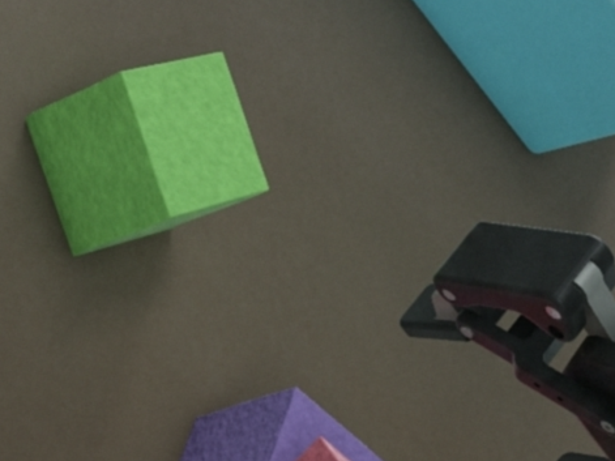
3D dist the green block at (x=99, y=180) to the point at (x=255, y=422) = 4.6 inches.
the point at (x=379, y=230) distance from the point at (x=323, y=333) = 3.0 inches.
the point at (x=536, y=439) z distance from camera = 40.1 inches.
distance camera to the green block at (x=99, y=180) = 31.6 inches.
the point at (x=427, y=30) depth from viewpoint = 41.2 inches.
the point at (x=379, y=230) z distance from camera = 38.3 inches.
